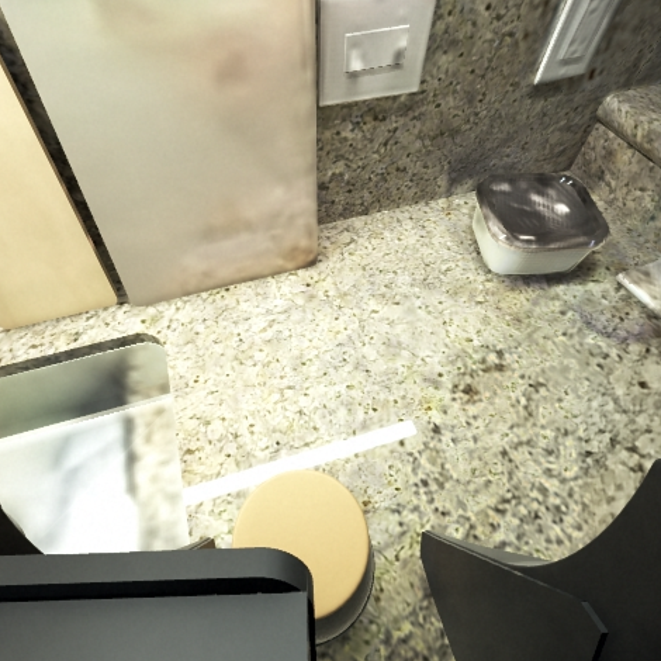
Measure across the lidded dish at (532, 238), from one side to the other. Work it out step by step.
Real size ≈ 13.3 cm
Opposite edges: (541, 173), (541, 274)
Apparent size = 274 - 173 = 101 px
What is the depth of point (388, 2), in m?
0.39
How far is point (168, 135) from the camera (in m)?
0.39
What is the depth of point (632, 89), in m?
0.56
